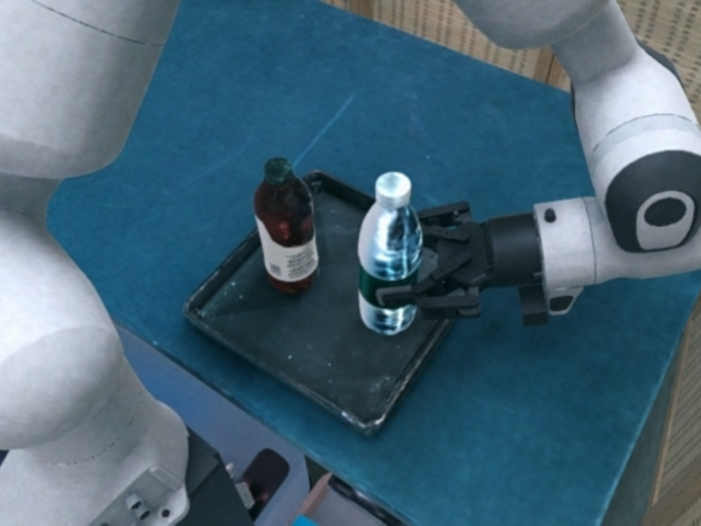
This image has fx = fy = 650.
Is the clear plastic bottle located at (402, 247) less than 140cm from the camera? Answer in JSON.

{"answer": true}

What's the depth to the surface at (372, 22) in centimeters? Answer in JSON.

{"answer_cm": 117.1}

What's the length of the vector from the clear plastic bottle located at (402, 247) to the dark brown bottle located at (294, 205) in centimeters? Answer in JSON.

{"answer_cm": 13.9}

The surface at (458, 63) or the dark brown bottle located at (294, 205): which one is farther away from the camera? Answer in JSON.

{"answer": "surface at (458, 63)"}

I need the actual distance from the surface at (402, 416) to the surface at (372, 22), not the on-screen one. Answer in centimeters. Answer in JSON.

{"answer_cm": 75.4}

